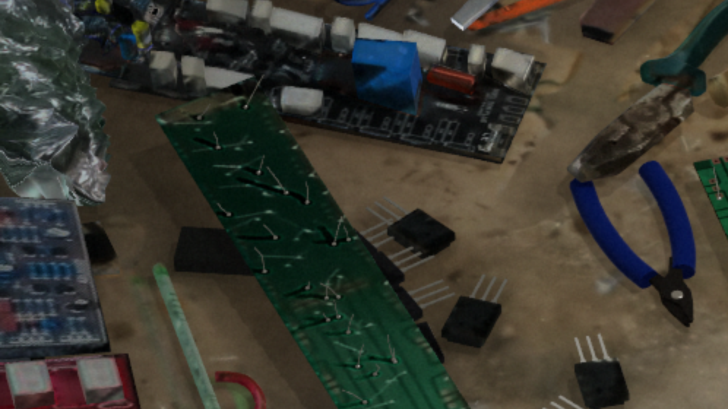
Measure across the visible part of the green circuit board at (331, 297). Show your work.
True size ≈ 5.3 cm
Edges: (286, 326), (378, 268)
Apparent size = √((378 - 286)² + (326 - 268)²) = 109 px
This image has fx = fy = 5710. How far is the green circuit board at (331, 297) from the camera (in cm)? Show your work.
Depth = focal length · true size / apparent size = 5710 · 5.3 / 109 = 277.6 cm
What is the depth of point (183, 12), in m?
2.810
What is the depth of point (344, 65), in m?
2.781
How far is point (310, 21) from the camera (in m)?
2.791
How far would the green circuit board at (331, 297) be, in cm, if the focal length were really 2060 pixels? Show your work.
Depth = focal length · true size / apparent size = 2060 · 5.3 / 109 = 100.2 cm
